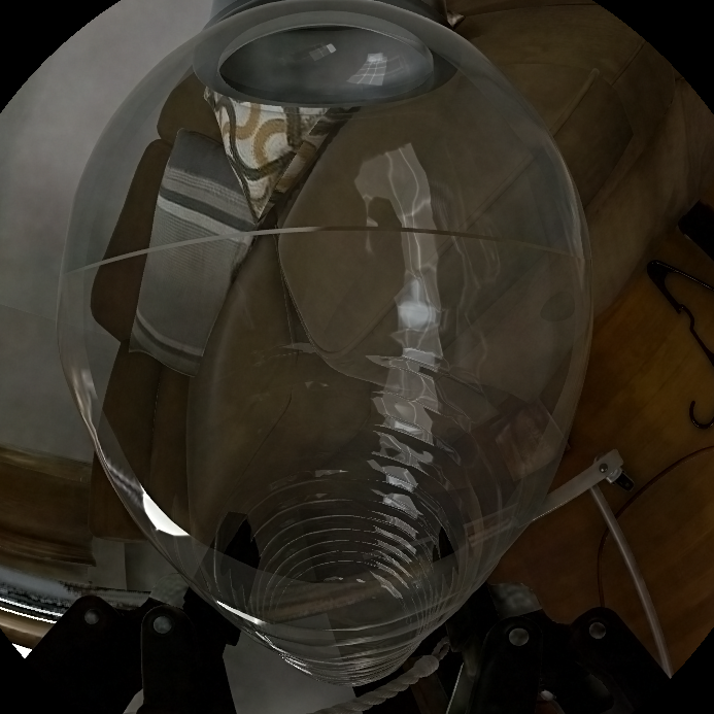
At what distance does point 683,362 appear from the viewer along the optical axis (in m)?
0.287

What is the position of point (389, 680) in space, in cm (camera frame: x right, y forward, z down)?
(2.5, 13.1, 24.0)

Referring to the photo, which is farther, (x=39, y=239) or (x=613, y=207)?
(x=39, y=239)

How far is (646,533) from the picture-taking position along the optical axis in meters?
0.261

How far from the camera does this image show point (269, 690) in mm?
180

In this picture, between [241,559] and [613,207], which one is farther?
[613,207]

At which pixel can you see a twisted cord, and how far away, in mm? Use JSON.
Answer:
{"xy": [413, 674], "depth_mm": 133}

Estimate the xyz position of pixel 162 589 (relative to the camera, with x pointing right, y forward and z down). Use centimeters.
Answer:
(-4.8, 4.8, 5.7)

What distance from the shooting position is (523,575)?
1.309ft

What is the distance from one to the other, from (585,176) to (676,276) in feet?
1.382

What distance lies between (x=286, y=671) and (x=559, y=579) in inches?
18.55

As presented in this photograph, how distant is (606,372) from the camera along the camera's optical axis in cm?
40.3

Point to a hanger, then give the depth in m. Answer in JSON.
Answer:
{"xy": [656, 268], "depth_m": 0.339}

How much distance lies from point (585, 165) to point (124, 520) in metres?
0.992

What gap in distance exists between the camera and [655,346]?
0.334 metres

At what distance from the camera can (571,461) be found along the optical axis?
41.4 cm

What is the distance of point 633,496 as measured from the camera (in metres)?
0.303

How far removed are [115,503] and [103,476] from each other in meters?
0.082

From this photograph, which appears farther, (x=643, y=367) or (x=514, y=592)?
(x=643, y=367)

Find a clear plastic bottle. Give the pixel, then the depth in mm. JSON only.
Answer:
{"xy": [178, 392], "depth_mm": 51}
